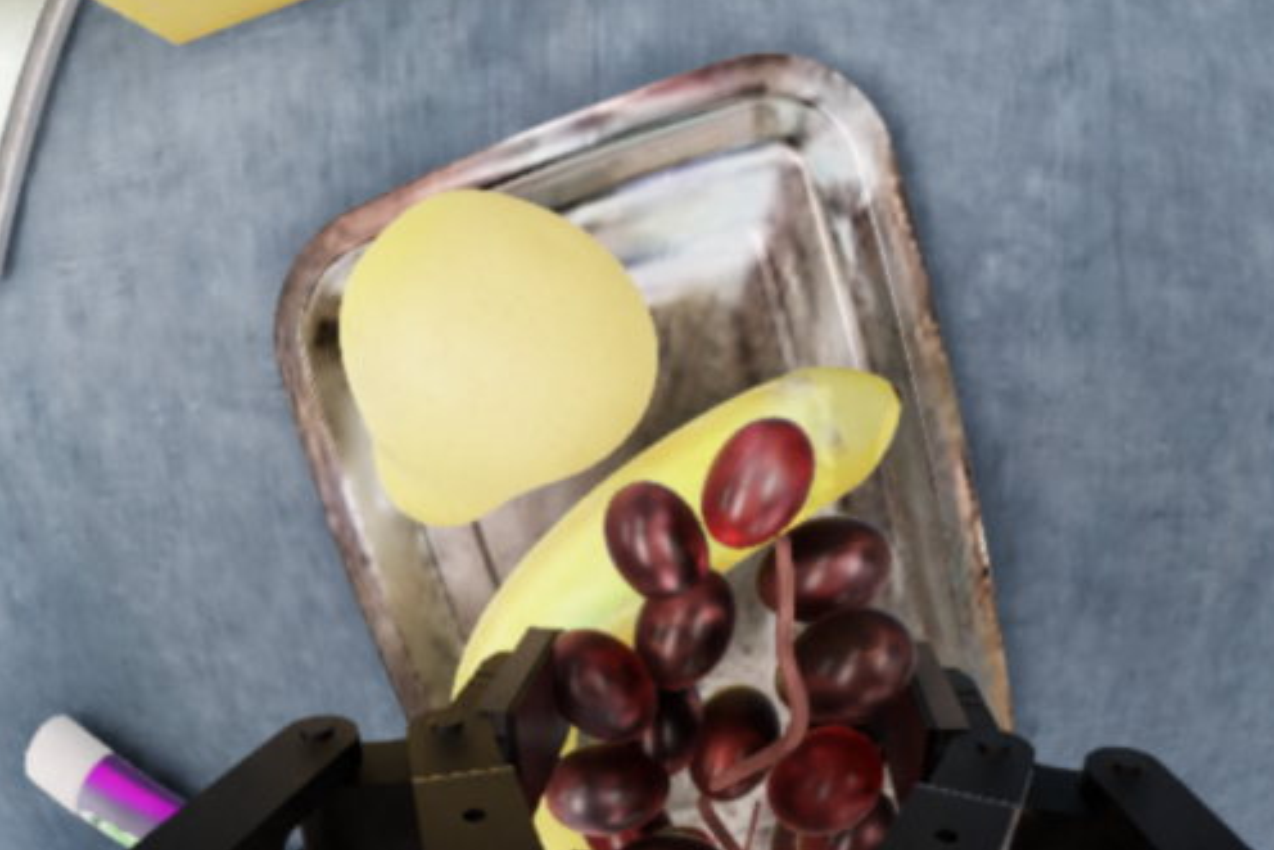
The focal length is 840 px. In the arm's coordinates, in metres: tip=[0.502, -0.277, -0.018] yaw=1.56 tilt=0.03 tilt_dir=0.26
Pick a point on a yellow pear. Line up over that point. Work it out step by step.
Yellow pear: pixel (563, 340)
Going straight down, the gripper lands at: (733, 562)
Error right in the picture ≈ -0.036 m
Error up in the picture ≈ 0.061 m
Picture right, in the arm's axes = (cos(yaw), sin(yaw)) = (cos(1.56), sin(1.56)) = (0.011, 1.000)
Picture up, in the arm's axes = (-sin(yaw), cos(yaw)) = (-1.000, 0.011)
Move = error right * picture right + error up * picture up = -0.036 * (0.011, 1.000) + 0.061 * (-1.000, 0.011) = (-0.061, -0.035) m
New position = tip + move = (0.502, -0.277) + (-0.061, -0.035) = (0.441, -0.312) m
Distance to move = sqrt((-0.061)^2 + (-0.035)^2) = 0.070 m
Already lined up (within 0.02 m)? 0.070 >= 0.02, so no
